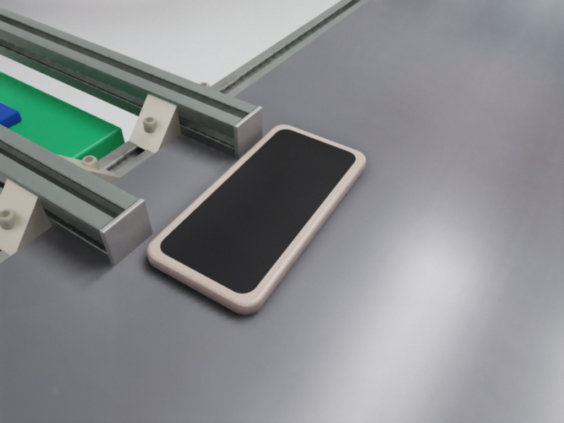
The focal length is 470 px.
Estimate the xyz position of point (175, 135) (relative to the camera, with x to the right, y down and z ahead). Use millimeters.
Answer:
(-79, -56, 345)

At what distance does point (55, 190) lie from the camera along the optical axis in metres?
0.263

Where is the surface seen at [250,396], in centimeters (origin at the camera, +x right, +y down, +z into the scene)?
(-1.4, 8.4, 21.1)

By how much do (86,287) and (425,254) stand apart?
0.191m

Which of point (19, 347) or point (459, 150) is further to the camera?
point (459, 150)

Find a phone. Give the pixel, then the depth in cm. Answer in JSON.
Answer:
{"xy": [220, 260], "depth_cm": 25.3}

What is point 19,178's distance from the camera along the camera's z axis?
10.60 inches

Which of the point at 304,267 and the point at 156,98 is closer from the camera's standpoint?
the point at 304,267

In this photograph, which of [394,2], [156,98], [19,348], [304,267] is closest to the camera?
[19,348]

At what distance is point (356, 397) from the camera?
8.34 inches

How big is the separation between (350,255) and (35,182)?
7.31 inches

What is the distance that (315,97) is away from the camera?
0.390 m

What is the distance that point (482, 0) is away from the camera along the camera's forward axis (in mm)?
550

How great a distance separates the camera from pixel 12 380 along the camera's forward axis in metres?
0.213

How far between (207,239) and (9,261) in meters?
0.111

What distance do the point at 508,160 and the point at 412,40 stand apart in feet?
0.630

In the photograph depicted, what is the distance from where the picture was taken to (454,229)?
11.33 inches

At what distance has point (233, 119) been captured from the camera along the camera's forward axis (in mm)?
317
